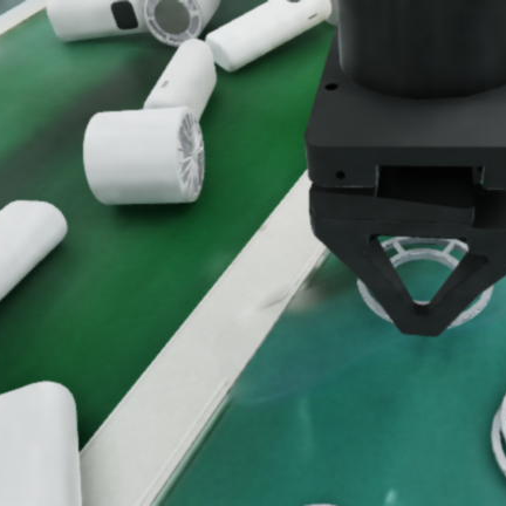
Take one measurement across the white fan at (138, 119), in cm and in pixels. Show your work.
Physical size ≈ 6.0 cm
Edge pixels: (96, 114), (200, 128)
Size in pixels = √((200 - 96)² + (128 - 114)²) = 105 px
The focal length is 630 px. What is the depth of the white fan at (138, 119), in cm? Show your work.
Distance = focal length × physical size / size in pixels = 630 × 6.0 / 105 = 36.0 cm
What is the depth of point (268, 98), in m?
0.450
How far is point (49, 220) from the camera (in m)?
0.345
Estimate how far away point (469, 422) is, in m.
0.236
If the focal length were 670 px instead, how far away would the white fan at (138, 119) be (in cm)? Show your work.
Distance = focal length × physical size / size in pixels = 670 × 6.0 / 105 = 38.3 cm
